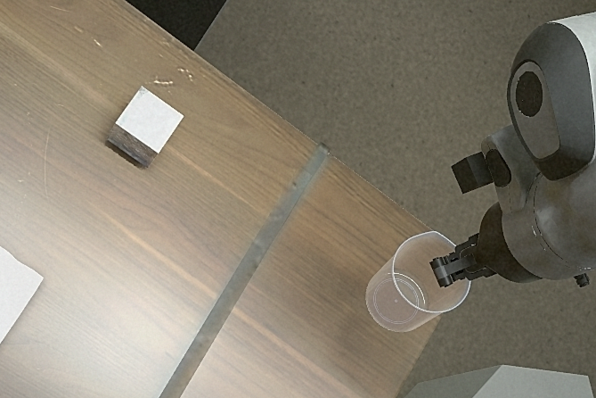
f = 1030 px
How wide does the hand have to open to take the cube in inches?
2.1 inches or so.
